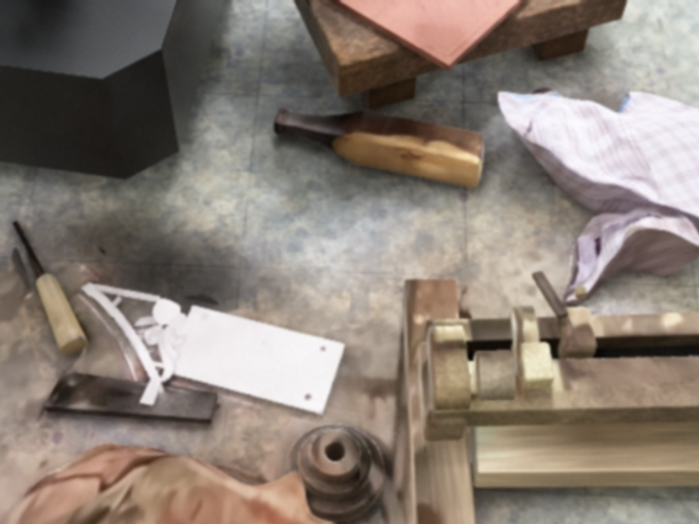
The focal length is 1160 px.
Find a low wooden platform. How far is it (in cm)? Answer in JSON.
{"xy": [382, 70], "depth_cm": 165.8}
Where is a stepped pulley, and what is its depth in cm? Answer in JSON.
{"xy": [332, 497], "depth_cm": 139.8}
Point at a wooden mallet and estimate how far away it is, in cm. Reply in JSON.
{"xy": [391, 144], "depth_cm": 165.2}
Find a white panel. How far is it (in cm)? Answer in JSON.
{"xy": [223, 348], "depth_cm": 154.3}
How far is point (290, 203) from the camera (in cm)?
166.9
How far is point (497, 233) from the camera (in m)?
1.64
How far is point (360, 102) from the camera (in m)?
1.76
